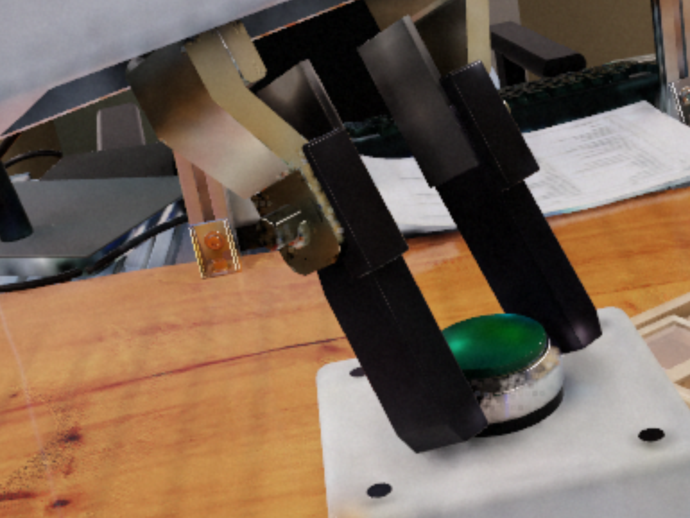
1. Find the distance between point 398,497 and the white printed papers located at 581,158. Use cm. Leave out the unit.
81.3
2. Distance between point 495,332 and point 38,257 please
Use cm. Leave out the unit.
79.4
3. Is point 140,495 farther from the camera than point 398,497?
Yes
4. Could you figure out which of point 142,434 and the white printed papers located at 581,158 is farther away?
white printed papers located at 581,158
5. Tell me the distance from the camera to point 69,517. Use cm. Leave out the unit.
65.2
